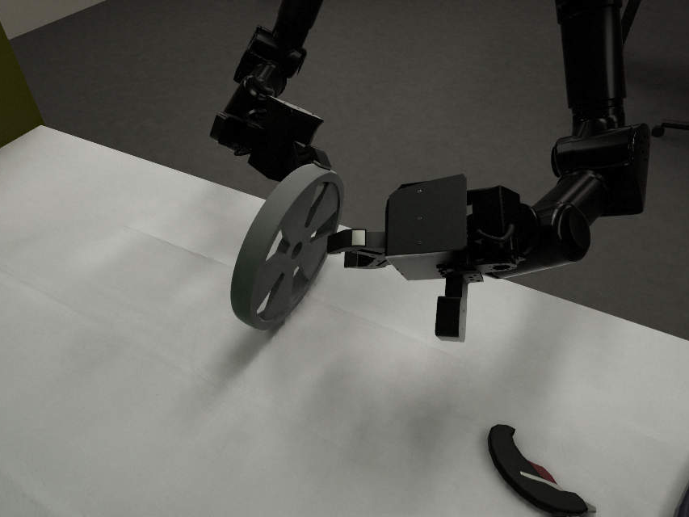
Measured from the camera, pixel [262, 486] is 738 mm away.
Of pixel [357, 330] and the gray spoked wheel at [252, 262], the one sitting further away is pixel [357, 330].
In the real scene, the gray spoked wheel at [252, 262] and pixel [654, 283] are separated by 1835 mm, point to point.
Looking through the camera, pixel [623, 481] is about 758 mm away.
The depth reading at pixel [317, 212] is 865 mm.
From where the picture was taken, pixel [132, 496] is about 723 mm away.
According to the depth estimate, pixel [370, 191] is 2422 mm from the camera.
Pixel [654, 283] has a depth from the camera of 2029 mm.
